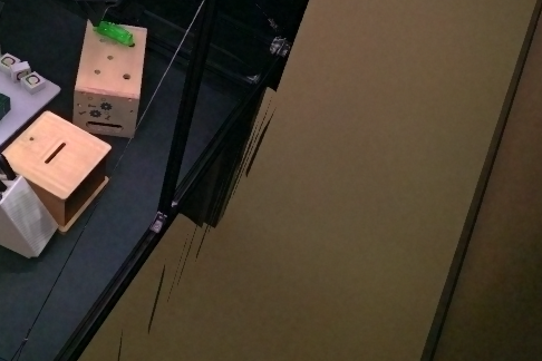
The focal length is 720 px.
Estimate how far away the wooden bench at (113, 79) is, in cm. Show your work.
Physical size ≈ 12.6 cm
Endpoints: (78, 74), (141, 83)
Size in pixels = √((141 − 78)² + (83 − 74)²) = 64 px
Depth = focal length × physical size / size in pixels = 720 × 12.6 / 64 = 141.8 cm
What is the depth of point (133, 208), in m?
1.418
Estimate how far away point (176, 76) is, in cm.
166.3
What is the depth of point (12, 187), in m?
1.232
